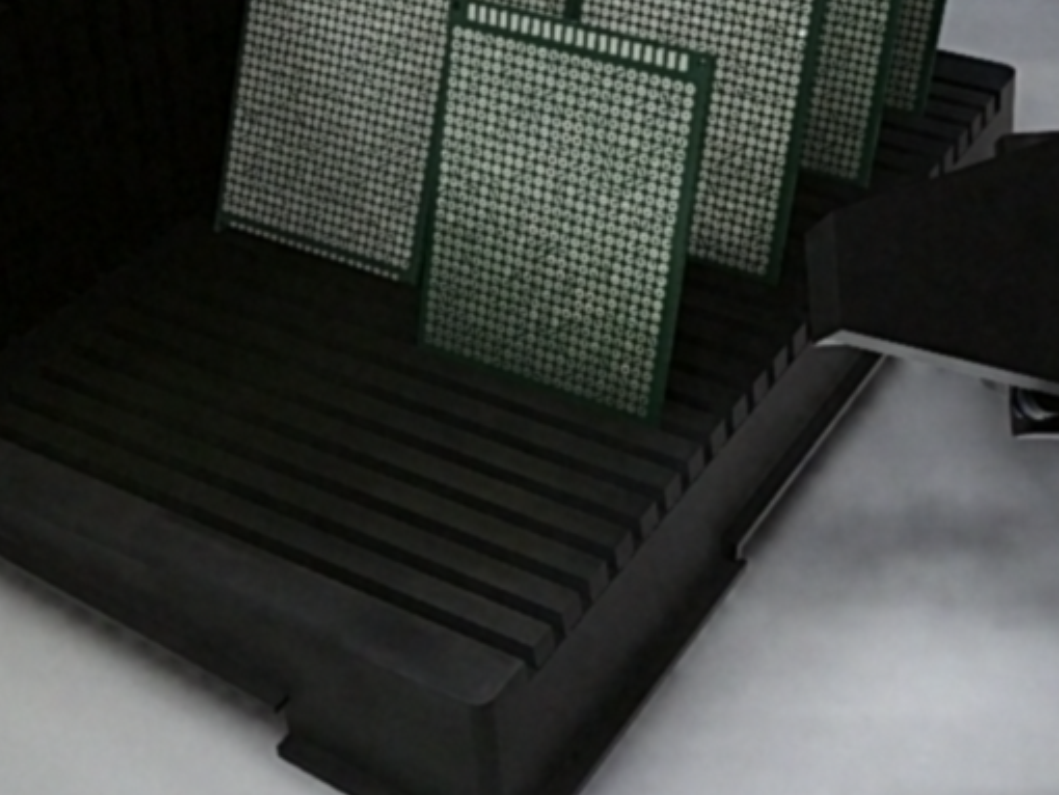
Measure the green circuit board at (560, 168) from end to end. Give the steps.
Real size ≈ 7.6 cm
Edge pixels: (527, 385), (583, 23)
Size in the image = √((583 - 527)² + (385 - 23)²) = 366 px
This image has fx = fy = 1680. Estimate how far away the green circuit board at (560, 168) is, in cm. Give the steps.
Depth = focal length × real size / size in the image = 1680 × 7.6 / 366 = 34.9 cm
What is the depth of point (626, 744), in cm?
32.6
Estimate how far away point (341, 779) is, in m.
0.312
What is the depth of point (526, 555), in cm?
31.3
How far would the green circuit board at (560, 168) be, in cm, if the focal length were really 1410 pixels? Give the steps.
Depth = focal length × real size / size in the image = 1410 × 7.6 / 366 = 29.3 cm
